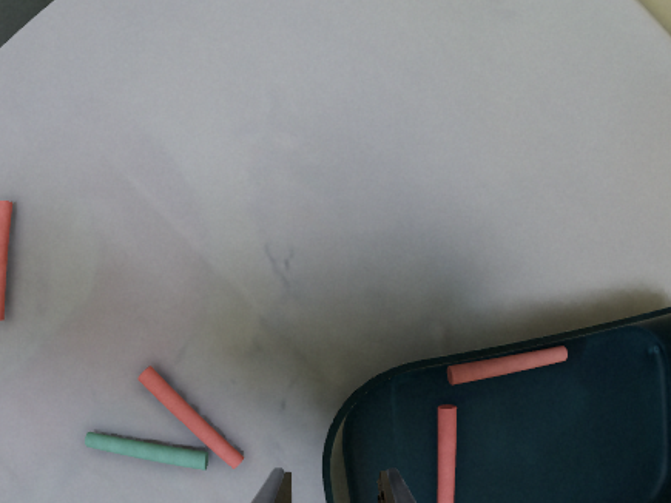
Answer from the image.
Query: Depth of pixel (431,367) from the viewer (centimetres)?
Result: 27.0 centimeters, roughly.
Query: how far away is the green chalk stick at (153,455) from the camera in this shot
I need it in centimetres.
Result: About 25.1 centimeters.
Query: Find the distance between the pink chalk stick at (5,207) and the camera. I need it in centimetres.
Result: About 26.1 centimeters from the camera.
